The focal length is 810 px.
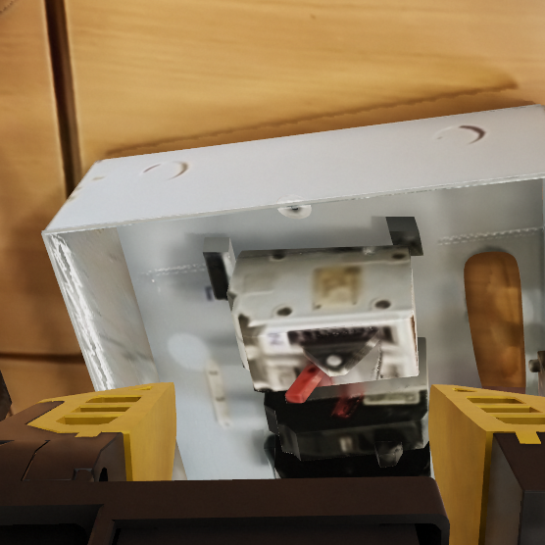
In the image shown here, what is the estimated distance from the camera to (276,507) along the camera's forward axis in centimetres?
11.5

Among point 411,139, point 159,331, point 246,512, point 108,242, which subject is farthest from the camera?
point 159,331

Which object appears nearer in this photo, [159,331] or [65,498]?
[65,498]

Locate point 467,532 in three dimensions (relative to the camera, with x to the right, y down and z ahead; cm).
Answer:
(3.7, 4.9, 15.8)

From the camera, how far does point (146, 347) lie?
17.24 inches

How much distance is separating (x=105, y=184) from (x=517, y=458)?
259 mm

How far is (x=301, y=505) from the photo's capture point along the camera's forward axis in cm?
11.5

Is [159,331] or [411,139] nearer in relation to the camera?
[411,139]

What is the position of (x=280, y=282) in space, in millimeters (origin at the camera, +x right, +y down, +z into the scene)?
(4, 4, 378)

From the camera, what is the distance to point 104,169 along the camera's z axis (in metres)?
0.374

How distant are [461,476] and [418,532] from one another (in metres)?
0.042

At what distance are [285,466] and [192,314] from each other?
0.090 m

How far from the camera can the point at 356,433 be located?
379mm

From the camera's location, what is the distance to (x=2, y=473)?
0.123m

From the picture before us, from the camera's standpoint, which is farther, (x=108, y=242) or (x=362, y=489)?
(x=108, y=242)

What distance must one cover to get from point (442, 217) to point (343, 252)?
0.053 metres

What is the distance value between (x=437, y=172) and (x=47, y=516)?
0.761 feet

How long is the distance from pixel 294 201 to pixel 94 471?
0.646 ft

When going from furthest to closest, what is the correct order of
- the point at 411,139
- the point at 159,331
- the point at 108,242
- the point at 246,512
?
1. the point at 159,331
2. the point at 108,242
3. the point at 411,139
4. the point at 246,512

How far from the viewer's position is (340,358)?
339mm

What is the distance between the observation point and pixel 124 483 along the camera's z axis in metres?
0.121

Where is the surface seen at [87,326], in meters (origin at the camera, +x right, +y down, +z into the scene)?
(-0.080, 0.023, 0.356)

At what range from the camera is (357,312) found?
0.352 meters
